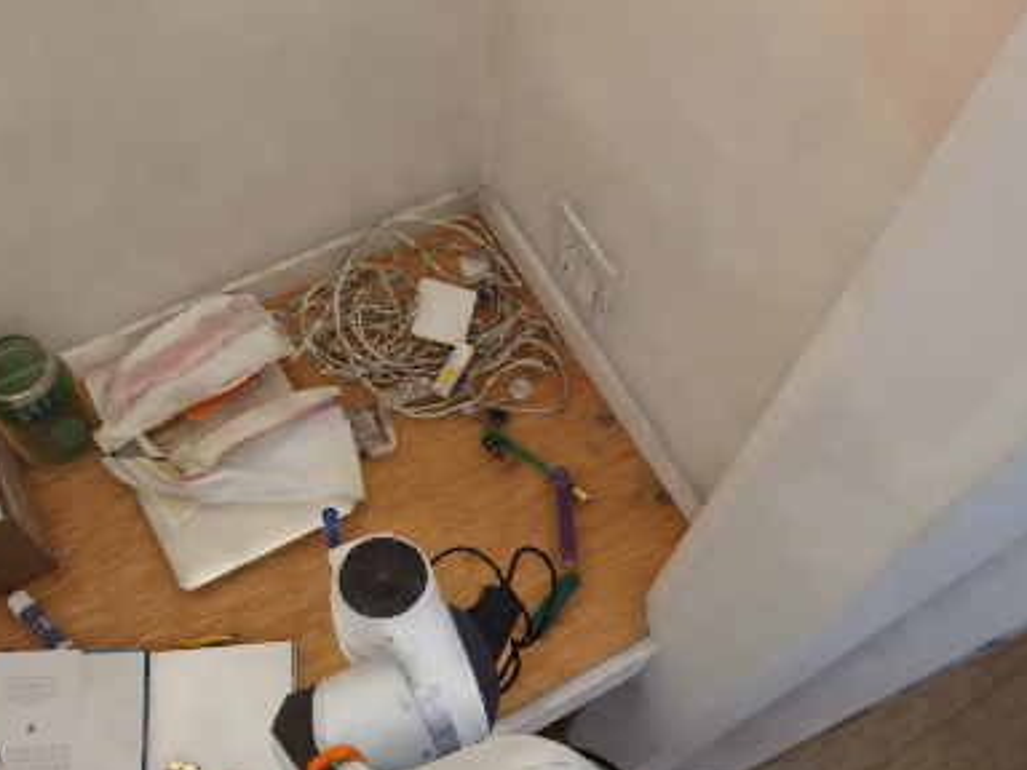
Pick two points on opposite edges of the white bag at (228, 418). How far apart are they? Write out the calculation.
True span ≈ 25.1 cm
Endpoints: (225, 294), (231, 505)
Span in the image = √((231 - 225)² + (505 - 294)²) = 211 px
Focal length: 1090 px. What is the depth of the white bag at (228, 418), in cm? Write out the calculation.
Depth = focal length · true span / span in the image = 1090 · 25.1 / 211 = 129.7 cm
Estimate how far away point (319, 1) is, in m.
1.036
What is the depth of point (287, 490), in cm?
126.1
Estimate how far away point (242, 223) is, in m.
1.256
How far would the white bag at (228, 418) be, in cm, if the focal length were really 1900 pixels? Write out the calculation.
Depth = focal length · true span / span in the image = 1900 · 25.1 / 211 = 226.0 cm
